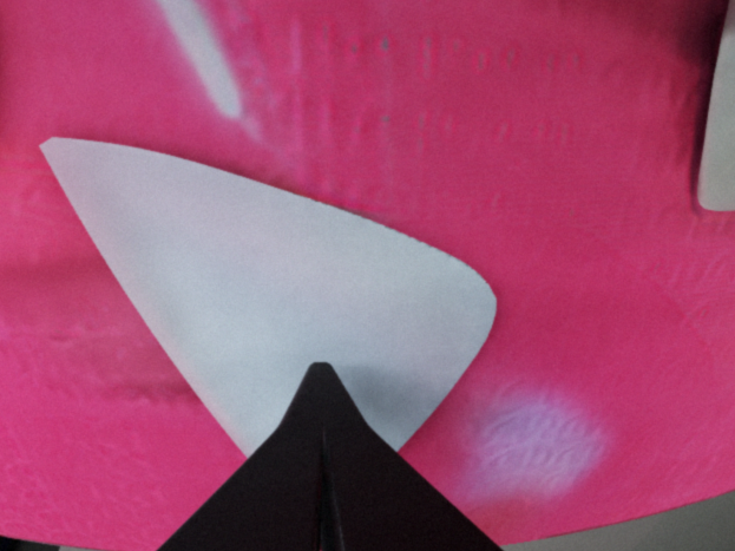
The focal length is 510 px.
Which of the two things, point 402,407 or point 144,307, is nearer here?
point 144,307

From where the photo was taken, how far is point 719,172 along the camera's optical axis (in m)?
0.11

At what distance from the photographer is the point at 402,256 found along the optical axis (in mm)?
115

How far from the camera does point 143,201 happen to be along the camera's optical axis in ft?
0.33

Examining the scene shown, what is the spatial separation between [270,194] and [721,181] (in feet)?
0.38

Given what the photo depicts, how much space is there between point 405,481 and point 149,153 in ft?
0.26

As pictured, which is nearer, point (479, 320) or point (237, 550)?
point (237, 550)

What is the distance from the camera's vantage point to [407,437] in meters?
0.15

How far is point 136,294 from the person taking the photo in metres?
0.11

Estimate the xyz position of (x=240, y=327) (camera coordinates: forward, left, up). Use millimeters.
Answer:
(121, 31, -13)

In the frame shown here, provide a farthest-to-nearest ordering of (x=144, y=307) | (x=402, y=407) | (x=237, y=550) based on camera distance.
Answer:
(x=402, y=407) > (x=144, y=307) > (x=237, y=550)

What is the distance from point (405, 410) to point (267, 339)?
0.152 ft

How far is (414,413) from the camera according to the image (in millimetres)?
143

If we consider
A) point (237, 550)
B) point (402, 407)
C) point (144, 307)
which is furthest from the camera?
point (402, 407)

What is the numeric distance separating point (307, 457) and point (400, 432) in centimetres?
8.1

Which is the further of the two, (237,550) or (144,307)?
(144,307)

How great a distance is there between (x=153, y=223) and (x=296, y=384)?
57mm

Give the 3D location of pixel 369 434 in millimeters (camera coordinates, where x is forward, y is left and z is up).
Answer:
(78, -1, -25)

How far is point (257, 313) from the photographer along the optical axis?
0.12 meters

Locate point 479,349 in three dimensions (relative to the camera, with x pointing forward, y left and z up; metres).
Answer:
(0.133, -0.030, -0.020)

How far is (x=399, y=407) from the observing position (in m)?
0.14

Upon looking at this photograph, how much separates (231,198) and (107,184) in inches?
1.10

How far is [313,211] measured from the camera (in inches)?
4.22
